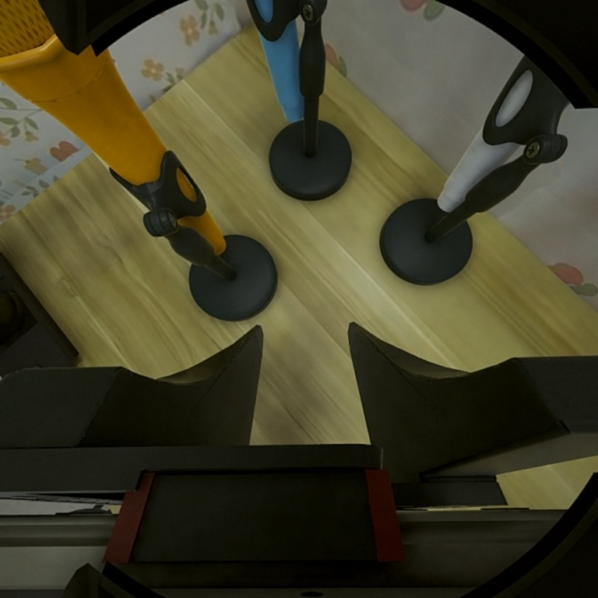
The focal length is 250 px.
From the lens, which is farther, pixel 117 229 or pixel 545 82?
pixel 117 229

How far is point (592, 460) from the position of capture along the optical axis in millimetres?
296

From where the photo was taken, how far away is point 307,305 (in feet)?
1.081

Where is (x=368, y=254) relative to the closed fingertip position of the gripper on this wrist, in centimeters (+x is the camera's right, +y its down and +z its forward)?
(8.9, -7.3, 18.8)

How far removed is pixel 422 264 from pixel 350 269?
88mm

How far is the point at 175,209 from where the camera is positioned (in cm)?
17.9

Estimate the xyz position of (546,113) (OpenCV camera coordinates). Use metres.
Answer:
(0.153, -0.115, 0.157)

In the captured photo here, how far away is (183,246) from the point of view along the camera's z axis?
188 mm

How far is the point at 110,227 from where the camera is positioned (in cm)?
35.2

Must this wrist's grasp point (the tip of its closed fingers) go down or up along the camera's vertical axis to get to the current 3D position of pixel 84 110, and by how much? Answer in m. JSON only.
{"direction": "up", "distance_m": 0.096}

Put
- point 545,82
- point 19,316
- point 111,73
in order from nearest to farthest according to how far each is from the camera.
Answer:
1. point 111,73
2. point 545,82
3. point 19,316

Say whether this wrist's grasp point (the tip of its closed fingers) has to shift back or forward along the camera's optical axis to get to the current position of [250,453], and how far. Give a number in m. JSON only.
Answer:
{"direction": "back", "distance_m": 0.117}

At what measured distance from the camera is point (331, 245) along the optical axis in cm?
33.9

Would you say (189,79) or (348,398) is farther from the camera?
(189,79)

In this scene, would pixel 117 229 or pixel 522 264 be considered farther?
pixel 117 229

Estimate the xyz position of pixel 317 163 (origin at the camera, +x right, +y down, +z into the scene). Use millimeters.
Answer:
(24, -179, 333)

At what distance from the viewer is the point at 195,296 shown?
1.048 ft

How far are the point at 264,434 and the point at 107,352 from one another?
0.230 metres

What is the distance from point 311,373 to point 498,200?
25.3cm

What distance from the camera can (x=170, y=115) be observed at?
14.68 inches

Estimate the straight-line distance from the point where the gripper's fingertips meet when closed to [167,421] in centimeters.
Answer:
10.1

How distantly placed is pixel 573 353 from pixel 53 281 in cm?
68.0

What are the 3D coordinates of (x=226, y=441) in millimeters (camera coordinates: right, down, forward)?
(-25, 50, 89)

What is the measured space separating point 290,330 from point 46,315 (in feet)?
1.052

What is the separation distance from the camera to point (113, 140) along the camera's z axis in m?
0.129

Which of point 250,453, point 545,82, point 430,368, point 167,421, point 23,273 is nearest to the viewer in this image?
point 250,453

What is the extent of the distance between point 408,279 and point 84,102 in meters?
0.318
